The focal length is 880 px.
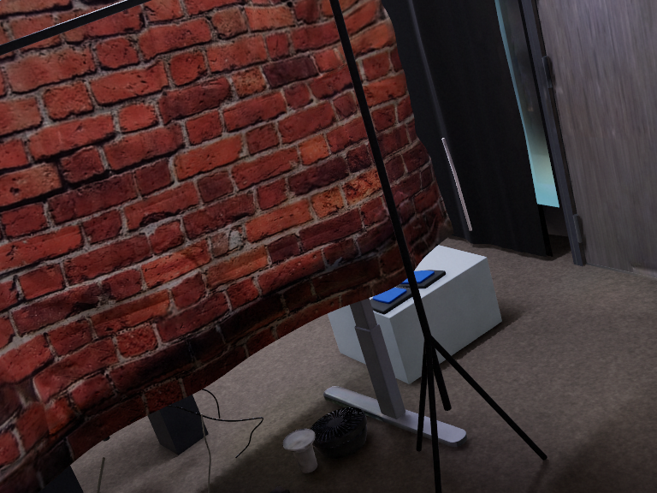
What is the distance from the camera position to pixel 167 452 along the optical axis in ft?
10.805

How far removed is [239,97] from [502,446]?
1427mm

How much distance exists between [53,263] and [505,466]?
1521 millimetres

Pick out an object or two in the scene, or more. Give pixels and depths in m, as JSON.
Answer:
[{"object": "floor fan", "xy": [333, 439], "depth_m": 2.908}, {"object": "white container", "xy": [306, 464], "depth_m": 2.912}]

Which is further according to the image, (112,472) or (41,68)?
(112,472)

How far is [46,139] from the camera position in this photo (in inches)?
70.19

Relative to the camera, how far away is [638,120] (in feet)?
10.295

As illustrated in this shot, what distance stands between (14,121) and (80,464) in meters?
2.005

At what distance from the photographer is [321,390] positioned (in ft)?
11.082

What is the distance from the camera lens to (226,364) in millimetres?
2128

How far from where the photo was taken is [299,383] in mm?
3476

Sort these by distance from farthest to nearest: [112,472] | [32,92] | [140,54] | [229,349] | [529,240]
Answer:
[529,240] > [112,472] > [229,349] > [140,54] > [32,92]

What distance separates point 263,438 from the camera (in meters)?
3.192

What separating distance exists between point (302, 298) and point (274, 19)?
700 millimetres

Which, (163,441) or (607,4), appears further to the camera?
(163,441)

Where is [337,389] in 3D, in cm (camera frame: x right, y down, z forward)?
(3.4, 53.2, 329.4)

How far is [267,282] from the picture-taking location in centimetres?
219.5

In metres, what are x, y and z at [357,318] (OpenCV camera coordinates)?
(0.094, 0.238, 2.903)
